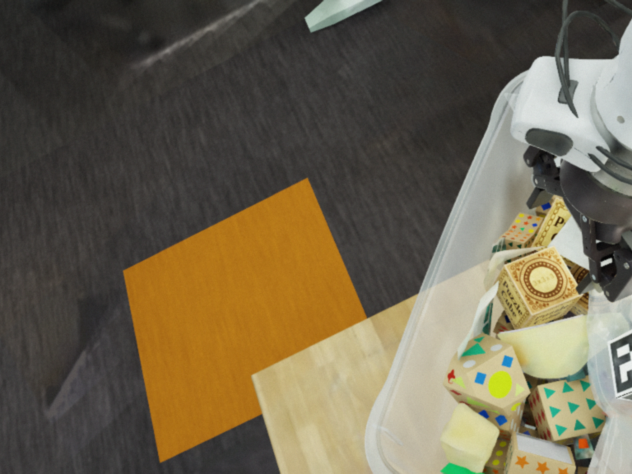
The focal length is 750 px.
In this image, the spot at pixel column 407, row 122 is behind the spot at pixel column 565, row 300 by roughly 1.4 metres.
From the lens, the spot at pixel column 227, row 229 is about 2.1 metres away.
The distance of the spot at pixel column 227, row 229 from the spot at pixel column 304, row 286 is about 0.3 metres.
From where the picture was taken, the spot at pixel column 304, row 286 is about 2.0 metres away.
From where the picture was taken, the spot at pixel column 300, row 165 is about 2.2 metres away.
